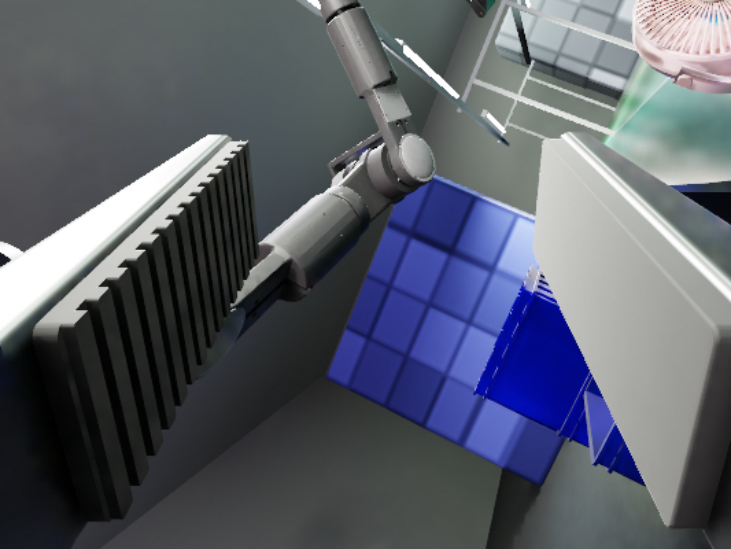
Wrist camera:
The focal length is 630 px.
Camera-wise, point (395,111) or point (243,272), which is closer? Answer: point (243,272)
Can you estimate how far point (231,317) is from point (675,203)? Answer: 591 mm
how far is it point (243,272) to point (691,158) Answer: 1007 mm
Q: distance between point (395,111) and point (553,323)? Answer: 1315 mm
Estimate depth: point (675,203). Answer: 69 mm
